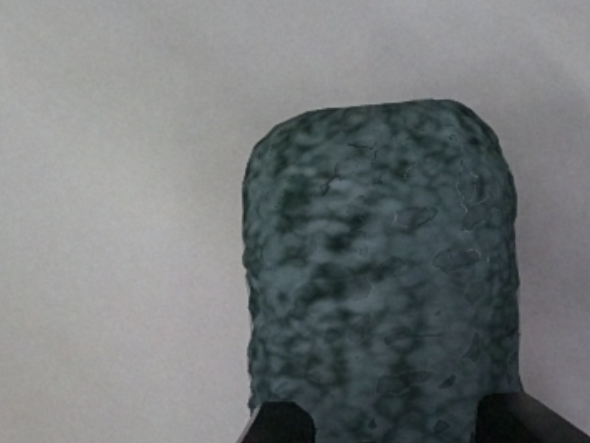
depth of the spot at pixel <140, 392>

It's roughly 214 millimeters from the lens.

Is the spot at pixel <584, 184> or is the spot at pixel <179, 397> the farther one from the camera?

The spot at pixel <179, 397> is further.

In this photo, does the spot at pixel <193, 276> lie less than 400 millimeters from the point the shot was taken from?

yes

